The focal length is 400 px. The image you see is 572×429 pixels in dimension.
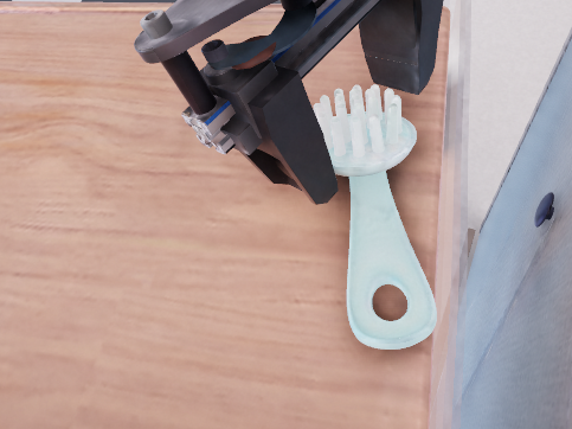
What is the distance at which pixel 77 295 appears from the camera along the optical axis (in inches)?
6.20

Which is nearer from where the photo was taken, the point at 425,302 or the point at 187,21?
the point at 187,21

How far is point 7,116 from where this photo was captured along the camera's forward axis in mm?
216

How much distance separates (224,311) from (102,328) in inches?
1.70

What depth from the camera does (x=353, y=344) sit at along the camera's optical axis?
0.412ft

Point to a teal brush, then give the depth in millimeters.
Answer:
(372, 266), 134 millimeters

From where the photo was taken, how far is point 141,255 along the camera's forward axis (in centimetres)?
16.1

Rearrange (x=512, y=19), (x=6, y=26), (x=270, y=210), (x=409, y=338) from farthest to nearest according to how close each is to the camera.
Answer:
(x=512, y=19) → (x=6, y=26) → (x=270, y=210) → (x=409, y=338)

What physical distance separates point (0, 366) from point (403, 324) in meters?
0.137

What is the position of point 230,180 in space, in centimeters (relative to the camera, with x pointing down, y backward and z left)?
(-1.3, -17.0, 2.1)

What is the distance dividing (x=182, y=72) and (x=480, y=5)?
139.5 centimetres

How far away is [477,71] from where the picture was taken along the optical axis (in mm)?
1071

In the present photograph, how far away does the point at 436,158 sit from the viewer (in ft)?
0.508

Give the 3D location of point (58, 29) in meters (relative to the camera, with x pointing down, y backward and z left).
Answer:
(-0.096, -0.245, 0.117)

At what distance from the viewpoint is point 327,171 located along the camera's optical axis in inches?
4.94

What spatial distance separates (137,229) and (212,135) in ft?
0.255

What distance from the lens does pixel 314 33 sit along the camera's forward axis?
0.367ft

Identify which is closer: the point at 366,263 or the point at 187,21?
the point at 187,21
